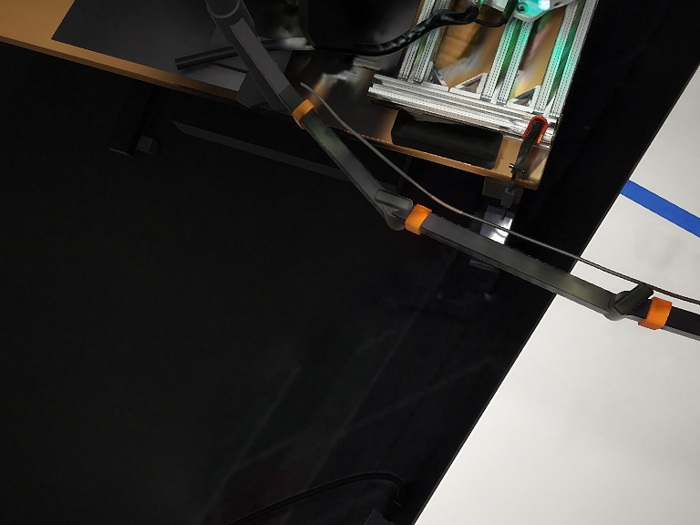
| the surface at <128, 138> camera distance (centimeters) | 173 |
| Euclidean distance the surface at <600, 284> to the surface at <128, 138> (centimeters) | 133 |
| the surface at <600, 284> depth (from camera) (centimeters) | 85 |
